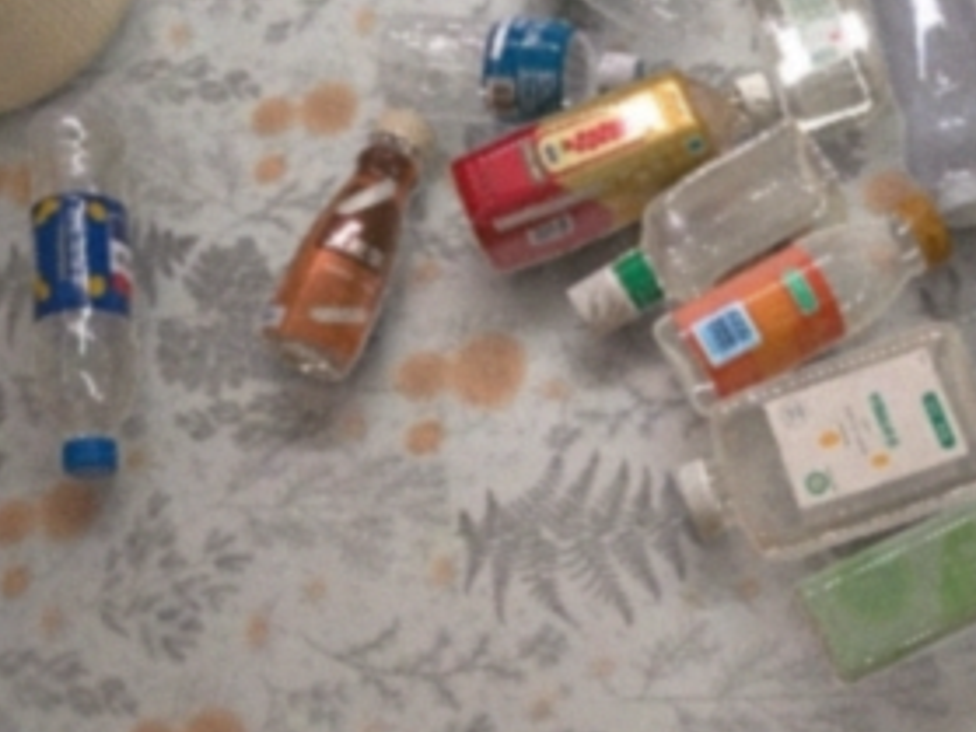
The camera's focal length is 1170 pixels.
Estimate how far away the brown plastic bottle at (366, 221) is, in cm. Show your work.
Actual span: about 15.6 cm
Endpoints: (294, 367), (409, 137)
Span in the image = sqrt((409 - 294)^2 + (367 - 137)^2) = 257 px
Depth = focal length * actual span / span in the image = 1170 * 15.6 / 257 = 71.0 cm
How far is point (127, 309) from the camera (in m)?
0.722
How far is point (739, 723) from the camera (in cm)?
60.8
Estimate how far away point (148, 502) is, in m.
0.718
